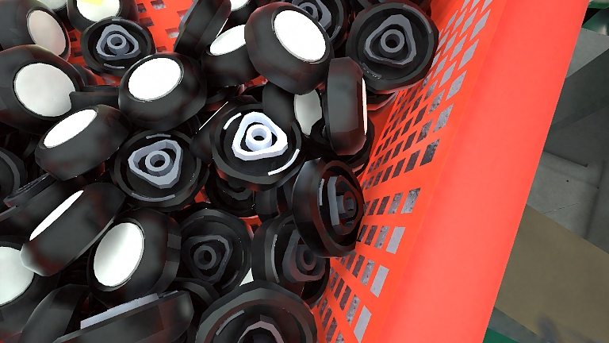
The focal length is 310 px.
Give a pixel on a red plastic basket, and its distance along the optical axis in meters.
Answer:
[503, 84], 0.058 meters

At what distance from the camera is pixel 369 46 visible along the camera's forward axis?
0.337 feet

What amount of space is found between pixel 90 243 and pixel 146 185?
2.5 centimetres

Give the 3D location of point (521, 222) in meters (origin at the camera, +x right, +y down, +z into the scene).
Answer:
(0.287, 0.068, 0.410)

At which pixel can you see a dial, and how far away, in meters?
(51,248), 0.079 meters

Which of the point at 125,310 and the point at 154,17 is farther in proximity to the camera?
the point at 154,17

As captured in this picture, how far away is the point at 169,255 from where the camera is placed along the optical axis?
90 millimetres

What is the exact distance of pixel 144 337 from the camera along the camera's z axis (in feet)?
0.22

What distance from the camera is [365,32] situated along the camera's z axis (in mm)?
108

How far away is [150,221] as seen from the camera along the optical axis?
92 millimetres

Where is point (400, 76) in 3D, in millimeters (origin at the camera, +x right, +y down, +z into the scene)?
(33, -33, 106)

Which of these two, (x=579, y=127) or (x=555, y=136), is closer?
(x=579, y=127)

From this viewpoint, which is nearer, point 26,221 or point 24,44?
point 26,221

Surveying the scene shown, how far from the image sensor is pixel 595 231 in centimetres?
56.0

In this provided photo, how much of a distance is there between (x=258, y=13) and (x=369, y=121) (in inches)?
2.07

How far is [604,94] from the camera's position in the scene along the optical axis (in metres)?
0.46

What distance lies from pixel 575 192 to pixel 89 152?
77.6cm

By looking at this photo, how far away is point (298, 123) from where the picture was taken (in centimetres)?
10.3

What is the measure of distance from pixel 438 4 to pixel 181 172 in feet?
0.40
